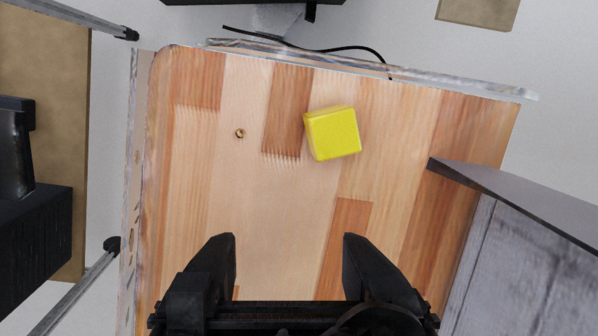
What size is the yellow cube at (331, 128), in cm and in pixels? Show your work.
Physical size ≈ 3.5 cm
Endpoints: (326, 107), (339, 157)
Size in pixels = √((339 − 326)² + (157 − 107)²) = 52 px
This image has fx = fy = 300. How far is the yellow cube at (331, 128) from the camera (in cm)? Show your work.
Depth = focal length × physical size ÷ size in pixels = 300 × 3.5 ÷ 52 = 20.2 cm
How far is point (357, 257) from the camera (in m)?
0.126
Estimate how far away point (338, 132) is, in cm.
18.4
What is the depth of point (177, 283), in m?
0.105
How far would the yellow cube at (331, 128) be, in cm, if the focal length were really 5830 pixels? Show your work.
Depth = focal length × physical size ÷ size in pixels = 5830 × 3.5 ÷ 52 = 392.4 cm
